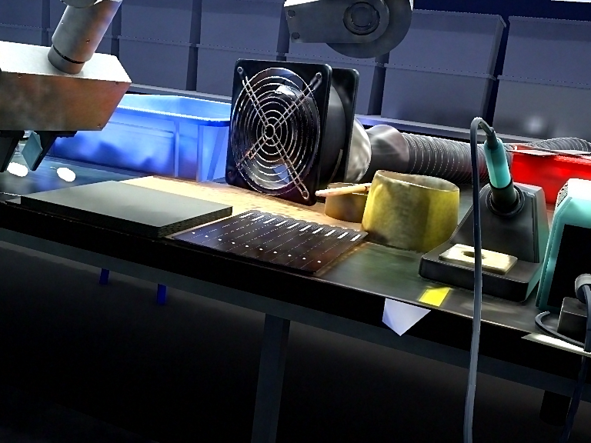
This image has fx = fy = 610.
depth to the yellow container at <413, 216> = 59.6 centimeters
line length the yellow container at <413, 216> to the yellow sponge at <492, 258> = 9.8 centimeters
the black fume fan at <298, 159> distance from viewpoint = 75.4 centimeters
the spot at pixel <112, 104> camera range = 71.8 centimeters
